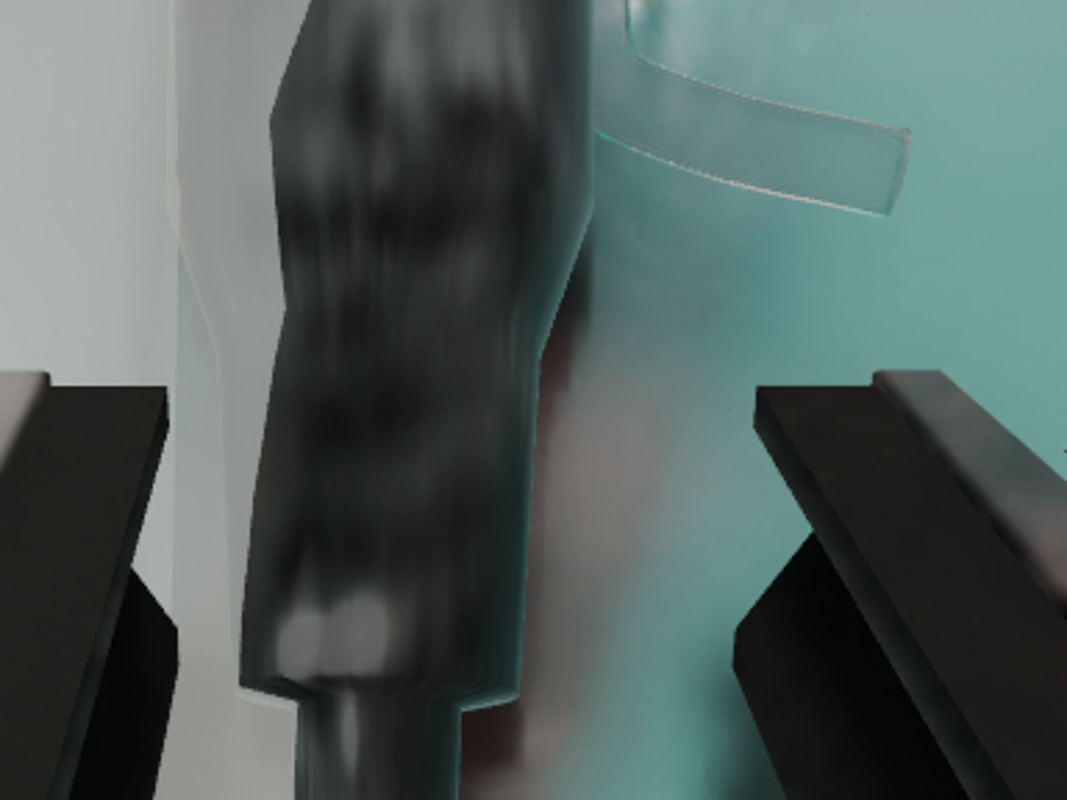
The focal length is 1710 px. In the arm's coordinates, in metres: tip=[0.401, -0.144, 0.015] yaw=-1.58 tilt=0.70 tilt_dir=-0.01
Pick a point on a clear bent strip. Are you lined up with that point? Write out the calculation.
Clear bent strip: at (698, 129)
Where the gripper would land, going straight down: (448, 562)
Gap right in the picture: about 0.021 m
Gap up in the picture: about 0.036 m
Picture right, in the arm's axes = (cos(yaw), sin(yaw)) = (cos(-1.58), sin(-1.58)) = (-0.009, -1.000)
Picture up, in the arm's axes = (-sin(yaw), cos(yaw)) = (1.000, -0.009)
Move = gap right * picture right + gap up * picture up = 0.021 * (-0.009, -1.000) + 0.036 * (1.000, -0.009) = (0.036, -0.021) m
Goal = tip + move = (0.401, -0.144) + (0.036, -0.021) = (0.437, -0.165) m
Length of the move = sqrt(0.036^2 + (-0.021)^2) = 0.042 m
Lined up (within 0.02 m)? 0.042 >= 0.02, so no
